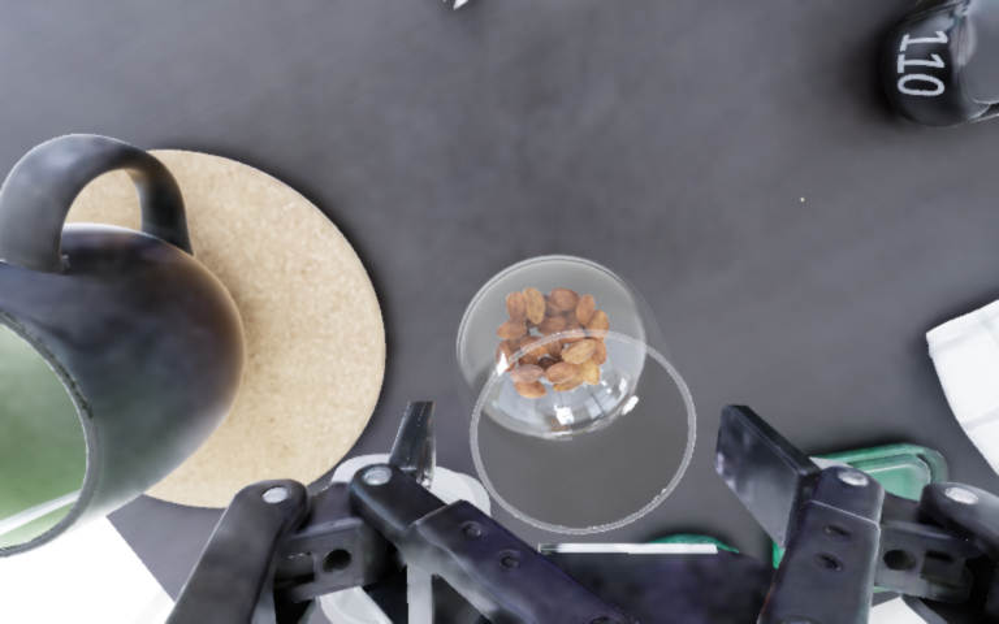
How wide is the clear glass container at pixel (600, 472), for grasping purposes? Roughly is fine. 7 cm
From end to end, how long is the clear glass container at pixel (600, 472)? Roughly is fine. 10 cm
